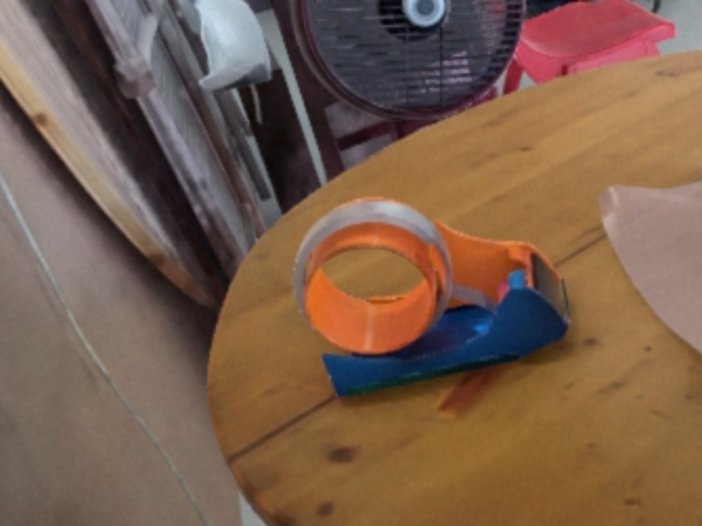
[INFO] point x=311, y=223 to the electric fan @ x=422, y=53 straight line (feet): 1.7
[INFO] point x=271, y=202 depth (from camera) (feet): 7.7
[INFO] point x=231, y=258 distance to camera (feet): 4.6
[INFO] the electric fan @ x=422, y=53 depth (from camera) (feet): 4.0
